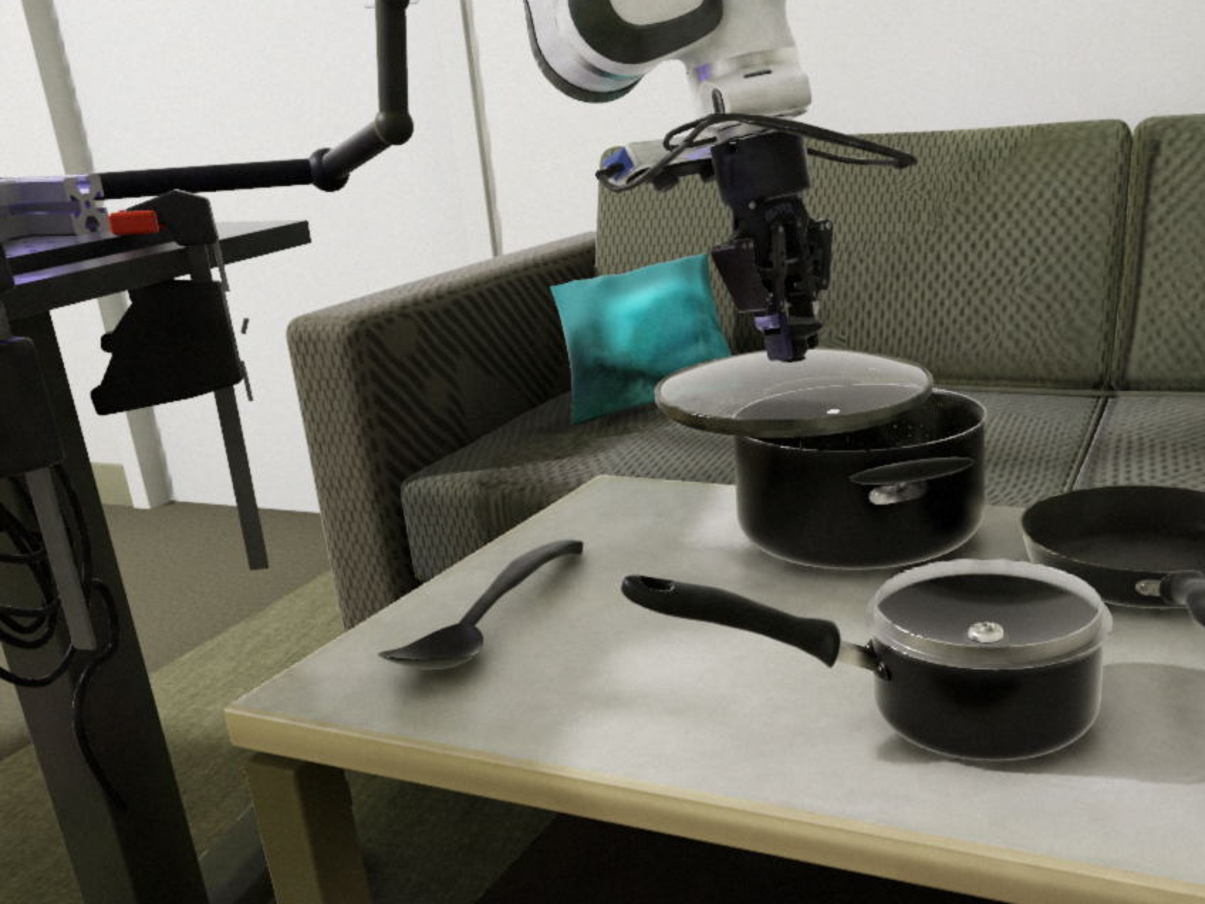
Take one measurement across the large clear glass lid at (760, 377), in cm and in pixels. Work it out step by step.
Physical size: about 22.8 cm
Edge pixels: (665, 377), (931, 377)
Apparent size = 931 - 665 = 266 px
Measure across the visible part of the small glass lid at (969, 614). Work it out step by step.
Physical size: about 15.2 cm
Edge pixels: (865, 614), (1110, 614)
Apparent size = 1110 - 865 = 245 px
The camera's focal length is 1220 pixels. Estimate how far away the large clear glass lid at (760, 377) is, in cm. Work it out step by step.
Distance from the camera = focal length * physical size / apparent size = 1220 * 22.8 / 266 = 104.6 cm
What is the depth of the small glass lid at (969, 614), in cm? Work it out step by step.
Distance from the camera = focal length * physical size / apparent size = 1220 * 15.2 / 245 = 75.7 cm
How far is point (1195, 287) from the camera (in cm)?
162.9
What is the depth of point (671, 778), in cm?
75.1
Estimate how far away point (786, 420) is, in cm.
92.6
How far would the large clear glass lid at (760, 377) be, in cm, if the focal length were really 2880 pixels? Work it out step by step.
Distance from the camera = focal length * physical size / apparent size = 2880 * 22.8 / 266 = 246.9 cm
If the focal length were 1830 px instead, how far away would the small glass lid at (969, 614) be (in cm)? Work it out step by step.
Distance from the camera = focal length * physical size / apparent size = 1830 * 15.2 / 245 = 113.5 cm
